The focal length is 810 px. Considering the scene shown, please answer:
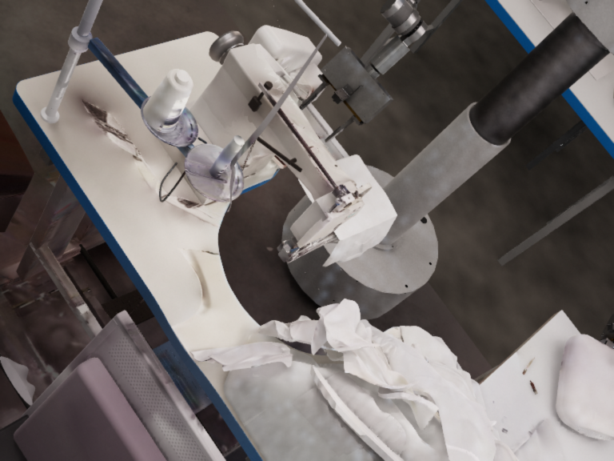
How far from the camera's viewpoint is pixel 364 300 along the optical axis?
267.8cm

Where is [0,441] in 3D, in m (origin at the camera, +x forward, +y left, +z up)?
(1.668, 0.633, -0.435)

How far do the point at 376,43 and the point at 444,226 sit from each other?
822mm

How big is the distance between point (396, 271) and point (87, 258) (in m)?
1.001

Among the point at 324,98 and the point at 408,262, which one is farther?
the point at 324,98

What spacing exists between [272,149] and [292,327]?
15.28 inches

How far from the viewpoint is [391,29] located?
3333mm

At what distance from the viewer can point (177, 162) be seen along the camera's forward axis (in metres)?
1.835

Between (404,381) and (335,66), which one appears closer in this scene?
(404,381)

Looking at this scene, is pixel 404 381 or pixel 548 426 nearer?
pixel 404 381

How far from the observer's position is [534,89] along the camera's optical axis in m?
2.113

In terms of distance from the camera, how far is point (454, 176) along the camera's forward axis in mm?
2397

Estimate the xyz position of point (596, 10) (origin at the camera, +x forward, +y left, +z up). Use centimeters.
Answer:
(189.6, -68.0, 51.5)

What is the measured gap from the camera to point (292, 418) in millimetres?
1504

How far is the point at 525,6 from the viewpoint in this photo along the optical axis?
9.854 ft

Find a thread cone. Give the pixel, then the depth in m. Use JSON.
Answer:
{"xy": [161, 118], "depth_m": 1.469}

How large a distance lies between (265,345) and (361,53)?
7.630ft

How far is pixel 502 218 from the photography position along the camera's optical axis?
3557 mm
